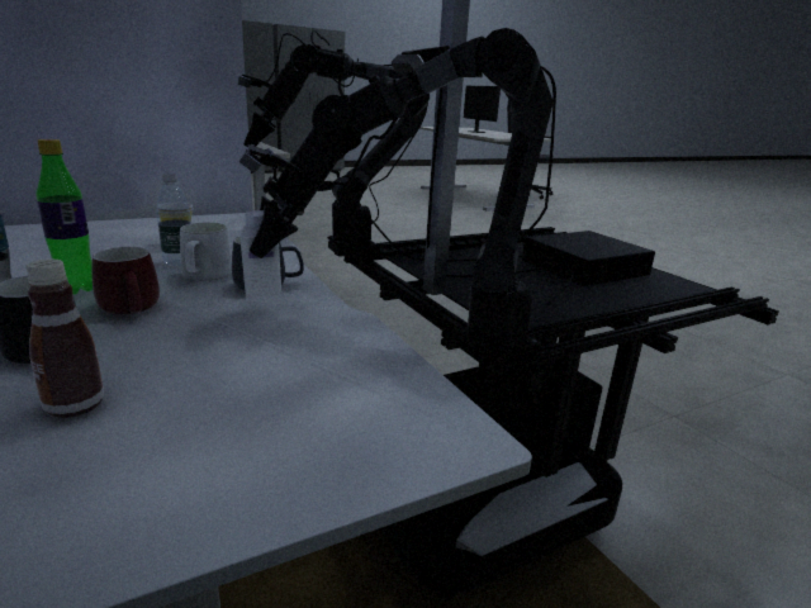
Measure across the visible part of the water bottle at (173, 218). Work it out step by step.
Actual size ≈ 17.6 cm
Endpoints: (173, 173), (173, 265)
Apparent size = 265 - 173 = 92 px
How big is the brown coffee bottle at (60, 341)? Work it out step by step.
Actual size ≈ 14.3 cm
Endpoints: (49, 285), (75, 416)
Apparent size = √((75 - 49)² + (416 - 285)²) = 134 px
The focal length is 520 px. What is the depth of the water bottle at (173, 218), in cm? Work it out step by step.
Depth = focal length · actual size / apparent size = 520 · 17.6 / 92 = 99.5 cm
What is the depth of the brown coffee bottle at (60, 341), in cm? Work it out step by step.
Depth = focal length · actual size / apparent size = 520 · 14.3 / 134 = 55.5 cm
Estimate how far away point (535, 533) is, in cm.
122.0
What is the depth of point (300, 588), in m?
1.24
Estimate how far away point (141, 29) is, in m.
1.27
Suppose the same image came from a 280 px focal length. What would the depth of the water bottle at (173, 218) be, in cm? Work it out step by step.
Depth = focal length · actual size / apparent size = 280 · 17.6 / 92 = 53.6 cm
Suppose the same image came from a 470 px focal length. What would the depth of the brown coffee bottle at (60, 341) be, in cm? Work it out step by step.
Depth = focal length · actual size / apparent size = 470 · 14.3 / 134 = 50.2 cm
